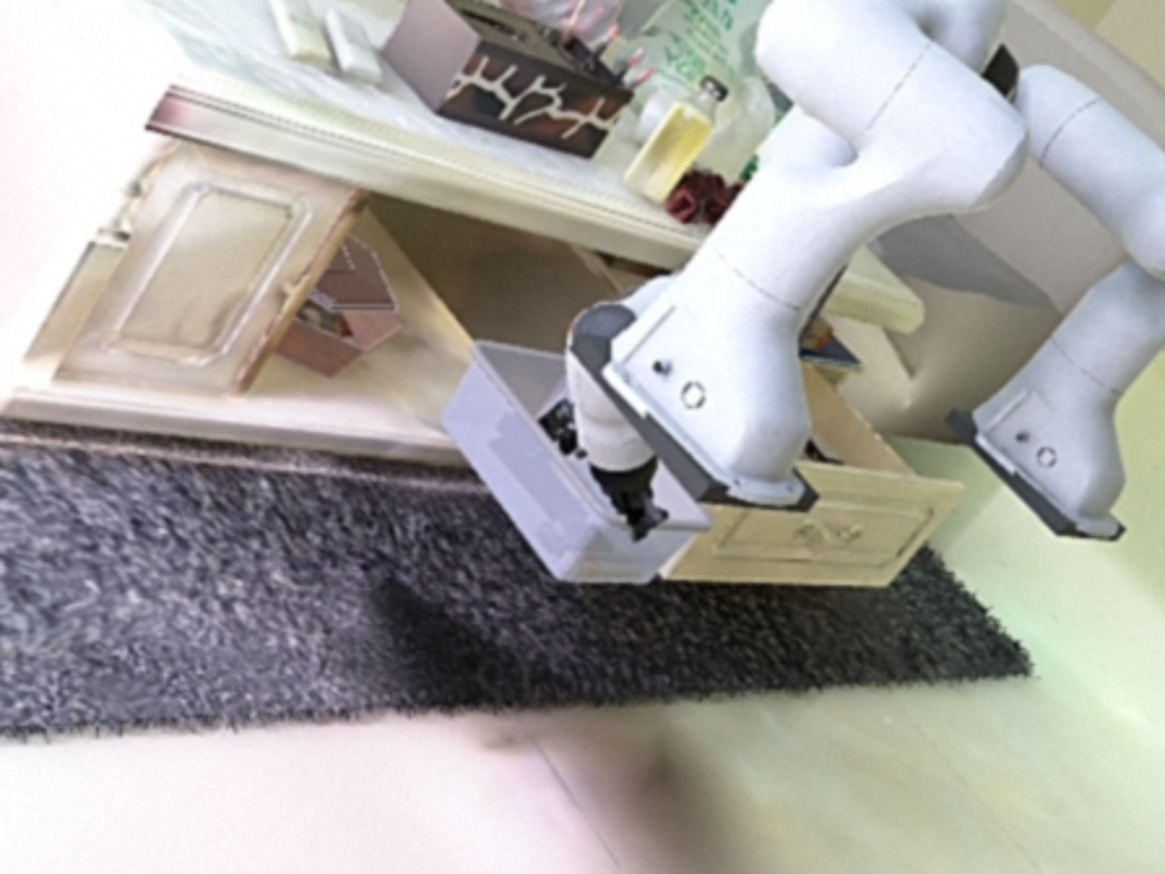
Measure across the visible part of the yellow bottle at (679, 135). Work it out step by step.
Physical size ≈ 14.7 cm
Opposite edges: (638, 195), (709, 95)
Size in the image = √((709 - 638)² + (195 - 95)²) = 123 px
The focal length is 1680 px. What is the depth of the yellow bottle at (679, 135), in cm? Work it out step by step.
Distance = focal length · physical size / size in the image = 1680 · 14.7 / 123 = 200.8 cm
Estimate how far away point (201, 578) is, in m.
1.655
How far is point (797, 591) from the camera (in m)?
2.491
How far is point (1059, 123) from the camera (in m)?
2.018
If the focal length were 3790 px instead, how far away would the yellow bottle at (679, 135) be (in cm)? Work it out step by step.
Distance = focal length · physical size / size in the image = 3790 · 14.7 / 123 = 453.0 cm
